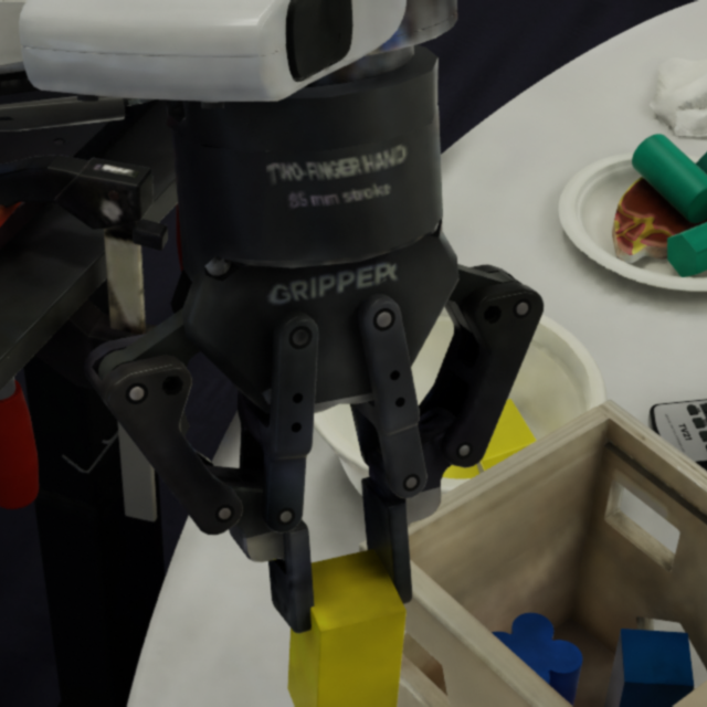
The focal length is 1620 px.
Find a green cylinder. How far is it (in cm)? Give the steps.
Position in the image: (654, 151)
Edges: (661, 194), (693, 161)
Size in the image = √((693 - 661)² + (194 - 161)²) = 46 px
True size ≈ 2.9 cm
Distance = focal length × true size / size in the image = 1620 × 2.9 / 46 = 102.1 cm
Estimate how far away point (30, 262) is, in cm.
73.4
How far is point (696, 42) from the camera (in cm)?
124.9
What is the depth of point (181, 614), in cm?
76.9
